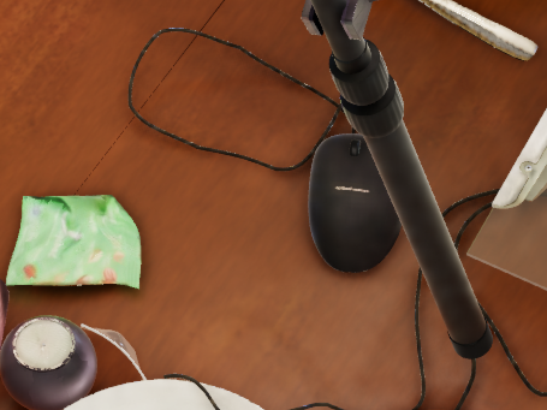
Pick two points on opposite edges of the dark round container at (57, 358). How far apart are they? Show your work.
Physical span ≈ 6.4 cm
Edges: (4, 387), (89, 339)
Span in the image = √((89 − 4)² + (387 − 339)²) = 98 px
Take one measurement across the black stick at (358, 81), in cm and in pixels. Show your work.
Physical span ≈ 3.0 cm
Edges: (337, 90), (387, 69)
Span in the image = √((387 − 337)² + (90 − 69)²) = 54 px
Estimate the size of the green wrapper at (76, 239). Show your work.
Physical span ≈ 8.5 cm
Edges: (18, 238), (140, 242)
Span in the image = √((140 − 18)² + (242 − 238)²) = 122 px
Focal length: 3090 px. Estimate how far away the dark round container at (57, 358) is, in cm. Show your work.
Depth = focal length × physical span ÷ span in the image = 3090 × 6.4 ÷ 98 = 201.8 cm
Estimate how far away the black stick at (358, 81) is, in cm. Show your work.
Depth = focal length × physical span ÷ span in the image = 3090 × 3.0 ÷ 54 = 171.7 cm
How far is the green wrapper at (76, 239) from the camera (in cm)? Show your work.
Depth = focal length × physical span ÷ span in the image = 3090 × 8.5 ÷ 122 = 215.3 cm
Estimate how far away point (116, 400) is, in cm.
204.7
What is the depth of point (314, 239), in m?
2.132
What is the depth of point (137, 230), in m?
2.144
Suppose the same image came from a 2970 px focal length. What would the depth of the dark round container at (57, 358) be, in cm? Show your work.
Depth = focal length × physical span ÷ span in the image = 2970 × 6.4 ÷ 98 = 194.0 cm
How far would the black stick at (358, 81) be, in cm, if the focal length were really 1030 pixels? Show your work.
Depth = focal length × physical span ÷ span in the image = 1030 × 3.0 ÷ 54 = 57.2 cm
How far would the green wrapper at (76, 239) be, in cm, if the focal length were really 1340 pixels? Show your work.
Depth = focal length × physical span ÷ span in the image = 1340 × 8.5 ÷ 122 = 93.4 cm
